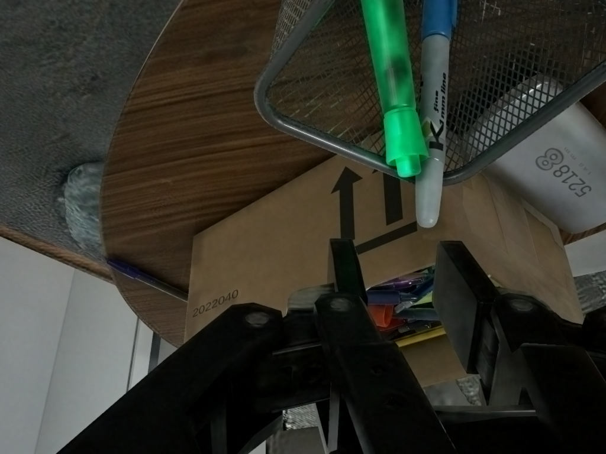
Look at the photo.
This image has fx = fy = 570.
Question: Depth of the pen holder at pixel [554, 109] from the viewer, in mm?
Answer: 203 millimeters

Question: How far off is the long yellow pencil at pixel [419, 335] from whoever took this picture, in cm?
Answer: 50.0 centimeters

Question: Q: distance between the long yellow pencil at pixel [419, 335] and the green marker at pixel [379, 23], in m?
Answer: 0.334 meters

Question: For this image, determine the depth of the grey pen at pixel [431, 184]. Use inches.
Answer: 8.8 inches

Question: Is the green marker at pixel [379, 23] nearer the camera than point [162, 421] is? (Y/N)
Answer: N

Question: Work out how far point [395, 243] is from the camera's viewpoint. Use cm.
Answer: 32.5 centimeters

